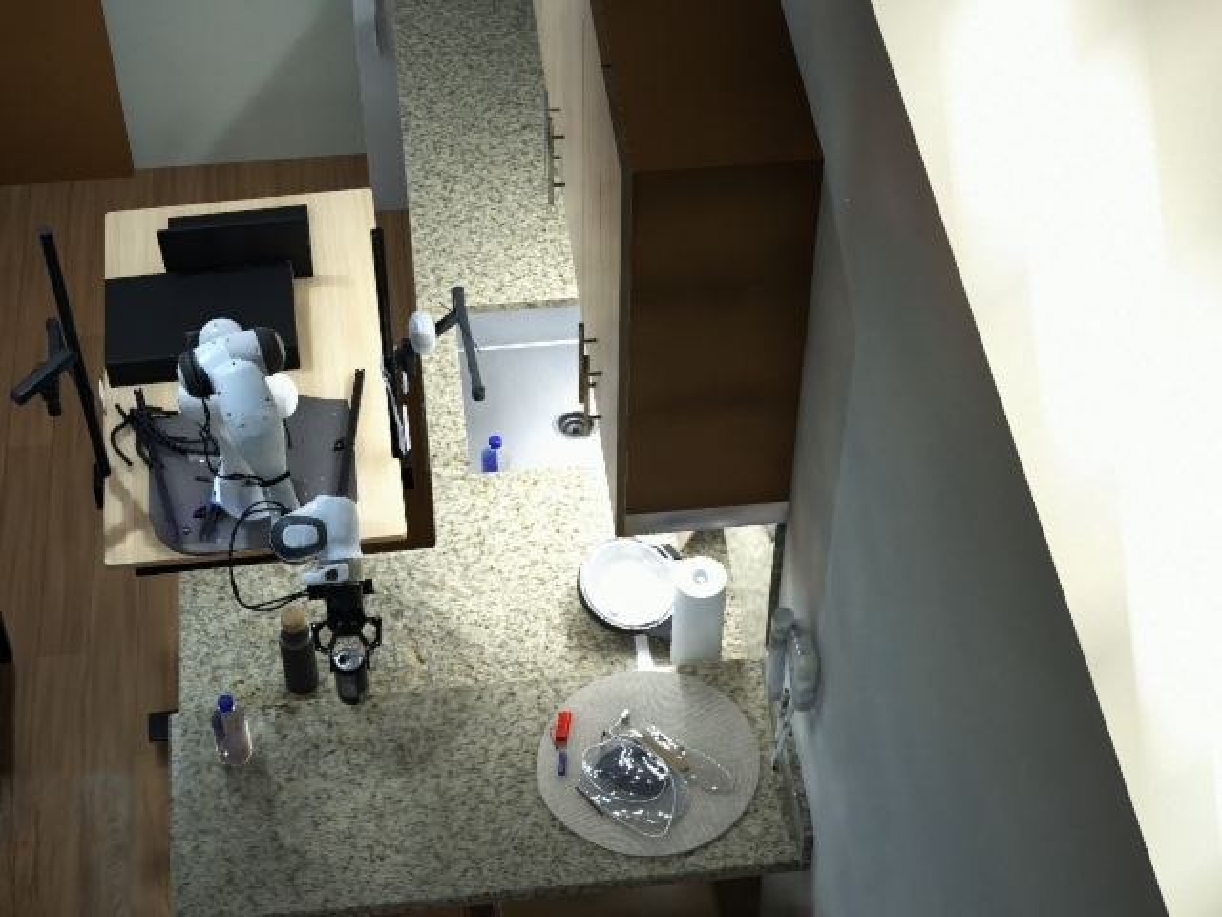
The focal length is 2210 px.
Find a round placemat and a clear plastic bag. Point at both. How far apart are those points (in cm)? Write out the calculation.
Round placemat: pixel (737, 753), depth: about 444.1 cm
Clear plastic bag: pixel (615, 765), depth: about 438.6 cm
Gap across the image: about 24.6 cm
Depth gap = 444.1 - 438.6 = 5.5 cm
Total distance = sqrt(gap across the image^2 + depth gap^2) = sqrt(24.6^2 + 5.5^2) = 25.2 cm
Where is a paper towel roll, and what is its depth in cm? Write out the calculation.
Pixel: (692, 612)
Edges: (672, 610), (723, 613)
Size in pixels = sqrt((723 - 672)^2 + (613 - 610)^2) = 51 px
Actual size: about 10.6 cm
Distance = focal length * actual size / size in pixels = 2210 * 10.6 / 51 = 459.3 cm
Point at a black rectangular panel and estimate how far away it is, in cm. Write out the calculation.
Pixel: (222, 239)
Edges: (162, 254), (311, 240)
Size in pixels = sqrt((311 - 162)^2 + (254 - 240)^2) = 150 px
Actual size: about 36.4 cm
Distance = focal length * actual size / size in pixels = 2210 * 36.4 / 150 = 536.3 cm
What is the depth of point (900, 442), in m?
3.164
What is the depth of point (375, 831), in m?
4.315
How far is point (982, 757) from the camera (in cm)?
282.9
